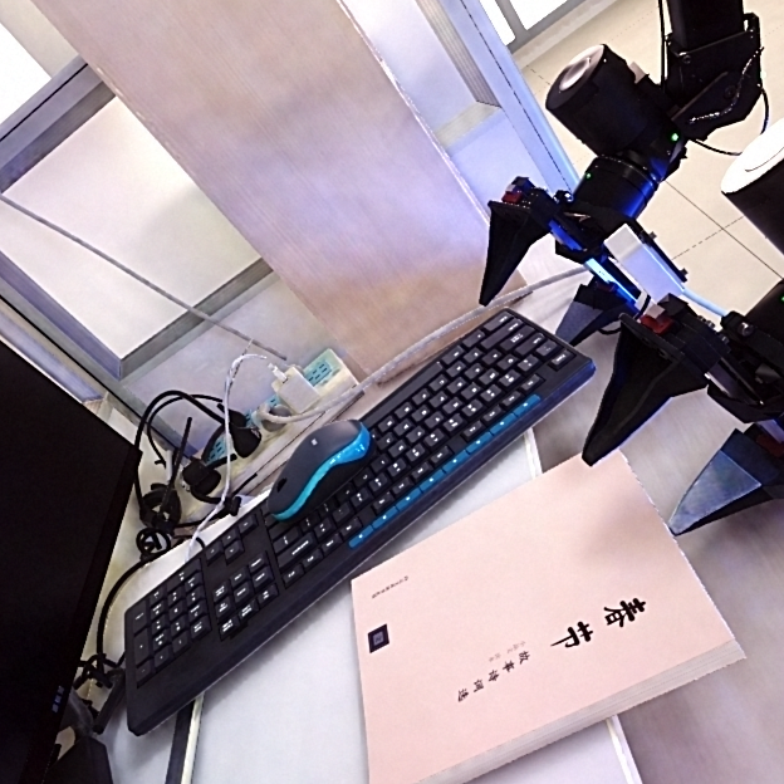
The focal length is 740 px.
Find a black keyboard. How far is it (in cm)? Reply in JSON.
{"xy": [410, 462], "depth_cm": 58.8}
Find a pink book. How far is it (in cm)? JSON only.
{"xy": [495, 658], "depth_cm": 42.4}
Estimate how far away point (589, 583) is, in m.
0.42
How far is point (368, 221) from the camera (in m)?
0.74
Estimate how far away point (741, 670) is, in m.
0.42
